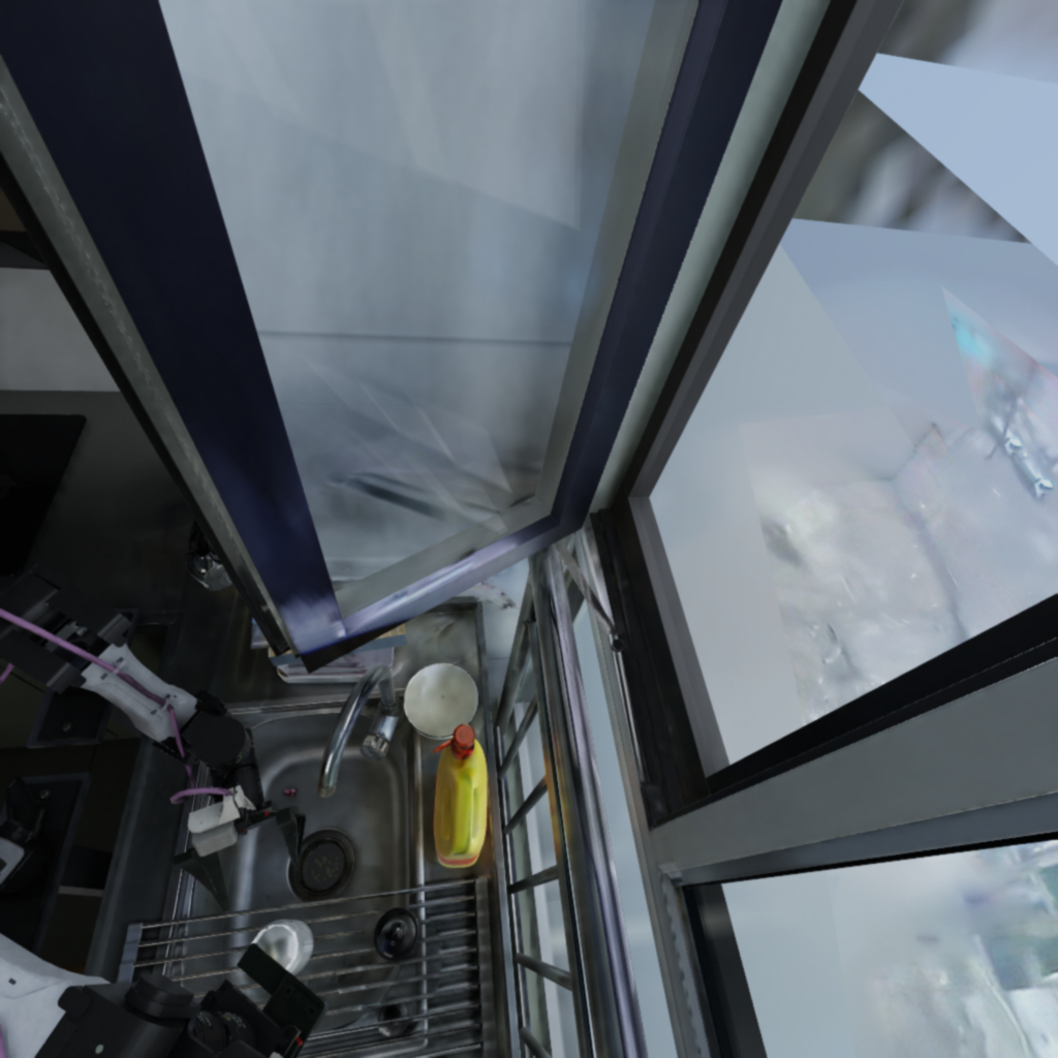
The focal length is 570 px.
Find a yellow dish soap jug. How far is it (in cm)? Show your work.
Position in the image: (460, 778)
Edge pixels: (435, 803), (486, 803)
Apparent span = 486 - 435 = 51 px
Physical span ≈ 6.8 cm
Distance from the camera = focal length * physical span / apparent span = 570 * 6.8 / 51 = 76.0 cm
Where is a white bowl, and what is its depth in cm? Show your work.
Position in the image: (445, 708)
Edge pixels: (410, 723), (471, 676)
Apparent span = sqrt((471 - 410)^2 + (723 - 676)^2) = 77 px
Physical span ≈ 12.2 cm
Distance from the camera = focal length * physical span / apparent span = 570 * 12.2 / 77 = 90.3 cm
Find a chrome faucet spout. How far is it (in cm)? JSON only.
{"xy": [324, 789], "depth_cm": 69.1}
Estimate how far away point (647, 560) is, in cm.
69.8
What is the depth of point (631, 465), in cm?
73.6
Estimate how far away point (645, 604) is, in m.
0.70
